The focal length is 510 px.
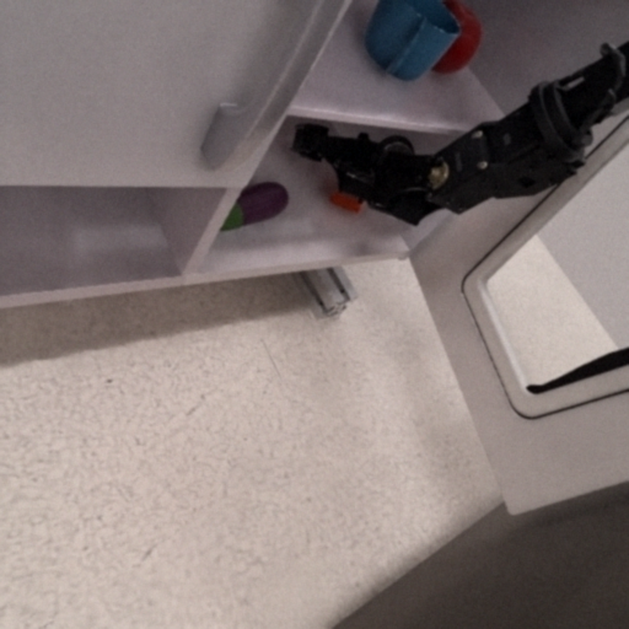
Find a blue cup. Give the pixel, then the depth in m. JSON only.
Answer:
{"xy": [398, 32], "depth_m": 0.312}

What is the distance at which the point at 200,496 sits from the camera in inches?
15.45

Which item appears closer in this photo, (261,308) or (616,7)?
(616,7)

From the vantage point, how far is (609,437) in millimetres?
344

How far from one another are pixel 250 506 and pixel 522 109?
34.4 centimetres

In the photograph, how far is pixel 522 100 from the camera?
1.304ft

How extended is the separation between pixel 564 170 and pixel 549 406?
17.3 cm

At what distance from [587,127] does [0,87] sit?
0.899ft

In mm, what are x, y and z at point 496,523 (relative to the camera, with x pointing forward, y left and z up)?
(455, -163, -188)

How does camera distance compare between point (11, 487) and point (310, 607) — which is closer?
point (11, 487)

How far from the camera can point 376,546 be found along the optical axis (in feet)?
1.462

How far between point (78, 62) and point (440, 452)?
487 millimetres

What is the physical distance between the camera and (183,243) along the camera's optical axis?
13.31 inches

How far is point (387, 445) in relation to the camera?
1.676ft

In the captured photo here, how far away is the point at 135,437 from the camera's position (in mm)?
391

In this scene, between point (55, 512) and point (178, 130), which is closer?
point (178, 130)

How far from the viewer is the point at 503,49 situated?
403 millimetres

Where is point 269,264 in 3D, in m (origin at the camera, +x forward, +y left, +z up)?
(0.396, 0.035, 0.039)
